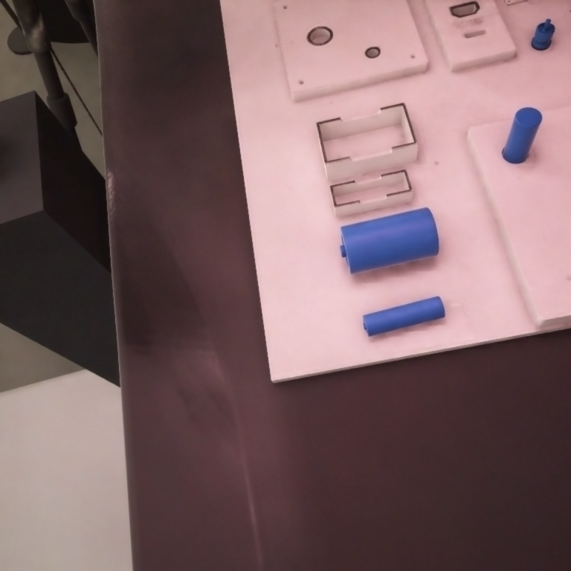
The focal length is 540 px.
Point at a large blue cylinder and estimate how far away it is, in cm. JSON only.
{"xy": [398, 233], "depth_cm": 33.6}
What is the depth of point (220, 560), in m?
0.311
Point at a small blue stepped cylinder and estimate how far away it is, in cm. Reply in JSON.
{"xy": [546, 31], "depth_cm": 40.6}
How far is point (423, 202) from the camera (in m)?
0.378
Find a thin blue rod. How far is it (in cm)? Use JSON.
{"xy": [373, 322], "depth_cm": 33.3}
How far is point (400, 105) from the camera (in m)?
0.391
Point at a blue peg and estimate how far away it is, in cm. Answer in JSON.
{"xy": [517, 137], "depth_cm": 34.3}
